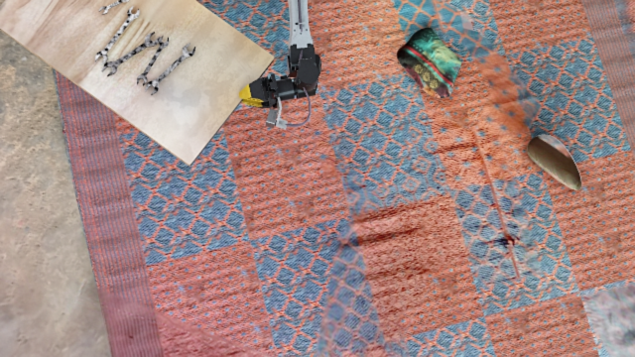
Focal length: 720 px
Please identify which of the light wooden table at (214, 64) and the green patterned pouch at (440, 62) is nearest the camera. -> light wooden table
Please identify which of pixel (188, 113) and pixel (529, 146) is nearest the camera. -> pixel (188, 113)
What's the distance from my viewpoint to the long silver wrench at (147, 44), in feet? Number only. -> 6.2
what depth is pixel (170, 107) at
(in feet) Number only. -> 6.1
